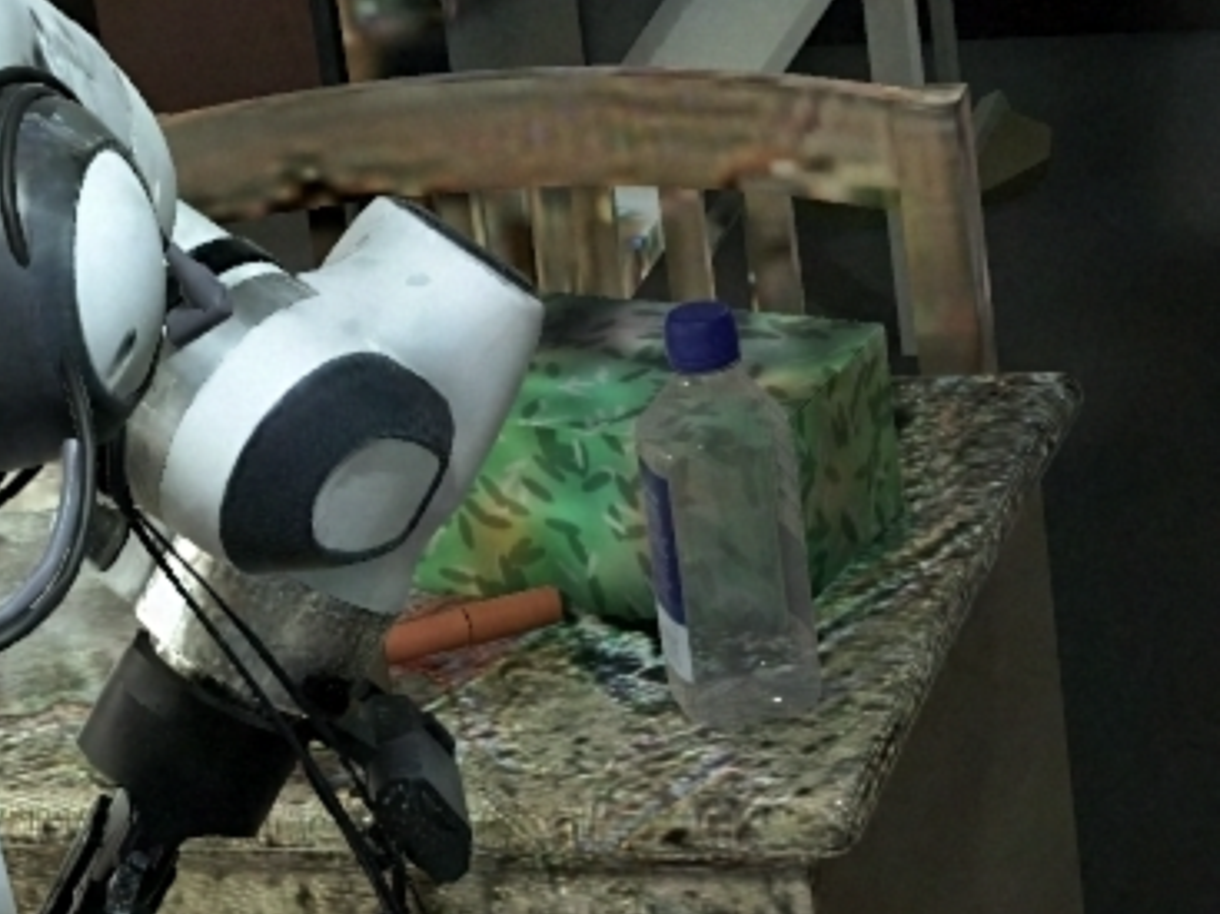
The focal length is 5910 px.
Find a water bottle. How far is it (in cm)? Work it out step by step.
Position in the image: (696, 543)
Edge pixels: (705, 372), (749, 724)
Size in the image = sqrt((749 - 705)**2 + (724 - 372)**2) = 355 px
Real size ~ 15.6 cm
Depth = focal length * real size / size in the image = 5910 * 15.6 / 355 = 259.7 cm
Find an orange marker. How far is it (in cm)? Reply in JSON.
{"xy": [410, 643], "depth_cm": 263.7}
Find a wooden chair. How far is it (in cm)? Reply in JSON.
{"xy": [586, 117], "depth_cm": 308.7}
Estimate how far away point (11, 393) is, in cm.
160.7
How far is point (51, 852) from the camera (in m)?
2.592
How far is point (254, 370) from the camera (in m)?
1.990
